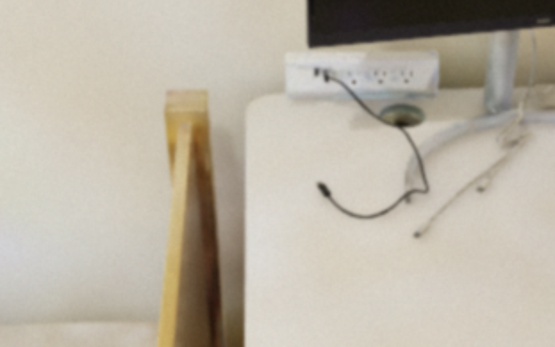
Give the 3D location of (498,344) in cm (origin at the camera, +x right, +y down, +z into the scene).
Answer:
(23.9, 18.5, 122.0)

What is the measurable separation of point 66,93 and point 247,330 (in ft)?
2.020

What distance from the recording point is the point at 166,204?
6.045 ft

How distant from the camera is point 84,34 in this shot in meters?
1.678

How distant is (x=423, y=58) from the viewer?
162.8 centimetres

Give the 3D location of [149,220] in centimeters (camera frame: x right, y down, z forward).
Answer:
(-20.2, 7.5, 185.9)

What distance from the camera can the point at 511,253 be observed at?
135.5 centimetres

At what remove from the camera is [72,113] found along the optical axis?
174.9 centimetres

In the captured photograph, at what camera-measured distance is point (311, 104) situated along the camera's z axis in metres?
1.668

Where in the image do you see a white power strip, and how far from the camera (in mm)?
[400, 83], 1647 mm

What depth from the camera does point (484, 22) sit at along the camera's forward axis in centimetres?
141.5

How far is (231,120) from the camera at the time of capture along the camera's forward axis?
69.30 inches
